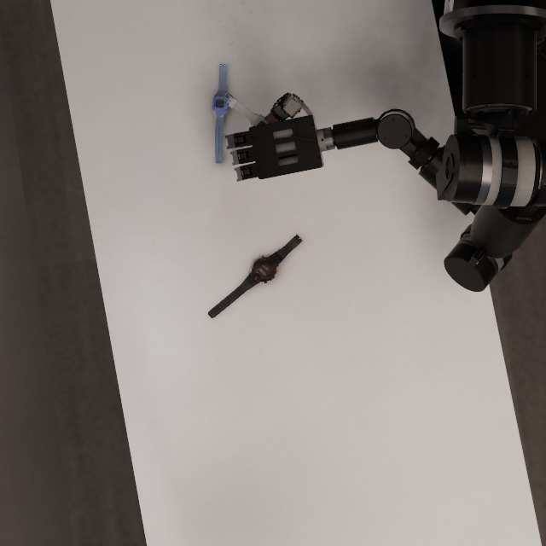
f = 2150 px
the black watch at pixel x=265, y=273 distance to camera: 4.49 metres
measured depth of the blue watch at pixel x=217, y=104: 4.55 metres
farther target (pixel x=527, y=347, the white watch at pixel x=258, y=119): pixel x=527, y=347
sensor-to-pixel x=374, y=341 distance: 4.48 metres
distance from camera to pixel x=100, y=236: 4.53 metres
